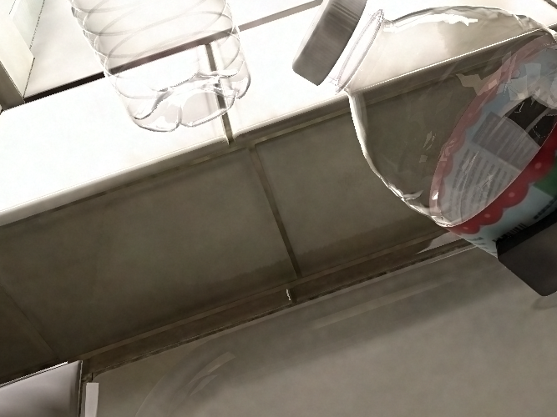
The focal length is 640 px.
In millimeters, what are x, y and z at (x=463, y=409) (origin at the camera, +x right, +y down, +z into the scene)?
(100, 109, 333)

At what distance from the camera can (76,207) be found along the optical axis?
0.917 feet

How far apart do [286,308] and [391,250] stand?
6.1cm

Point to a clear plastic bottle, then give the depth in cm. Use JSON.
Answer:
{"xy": [190, 47], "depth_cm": 26.3}

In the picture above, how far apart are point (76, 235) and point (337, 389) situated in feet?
0.469

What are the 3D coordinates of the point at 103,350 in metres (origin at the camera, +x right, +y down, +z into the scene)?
(-0.087, 0.072, 0.325)

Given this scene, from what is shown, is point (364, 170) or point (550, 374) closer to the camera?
point (364, 170)

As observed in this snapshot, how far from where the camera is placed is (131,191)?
0.279 metres

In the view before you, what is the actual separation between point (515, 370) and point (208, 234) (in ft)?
0.576

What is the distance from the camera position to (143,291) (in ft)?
1.015

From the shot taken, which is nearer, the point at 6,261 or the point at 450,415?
the point at 6,261

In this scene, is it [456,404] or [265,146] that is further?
[456,404]

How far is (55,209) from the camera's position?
27.9 cm

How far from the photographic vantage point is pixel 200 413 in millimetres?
294

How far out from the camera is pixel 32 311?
305 mm

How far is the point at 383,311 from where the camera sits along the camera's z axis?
0.984 feet

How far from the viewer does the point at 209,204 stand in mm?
289

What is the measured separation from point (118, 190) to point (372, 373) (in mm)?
148
